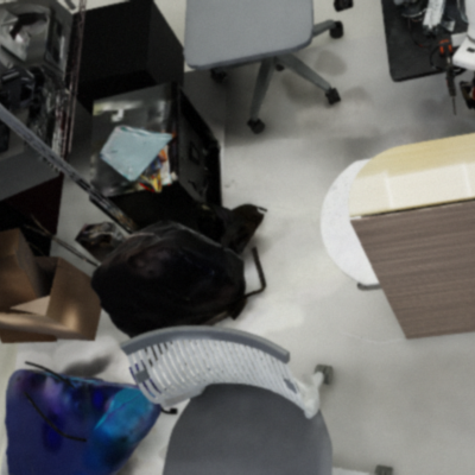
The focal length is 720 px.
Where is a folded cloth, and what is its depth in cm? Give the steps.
Pixel: (134, 147)
Endpoints: (108, 137), (169, 166)
Apparent size = sqrt((169 - 108)^2 + (166 - 137)^2) = 68 px
Actual size: about 22.7 cm
Depth = focal length * actual size / apparent size = 720 * 22.7 / 68 = 240.4 cm
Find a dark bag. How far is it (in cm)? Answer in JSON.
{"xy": [209, 219], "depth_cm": 250.9}
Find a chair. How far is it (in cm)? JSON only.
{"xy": [276, 36], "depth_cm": 247.7}
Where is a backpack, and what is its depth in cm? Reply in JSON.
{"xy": [159, 280], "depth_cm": 240.0}
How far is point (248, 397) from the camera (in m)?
2.050
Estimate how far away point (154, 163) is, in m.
2.399
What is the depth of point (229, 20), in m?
2.560
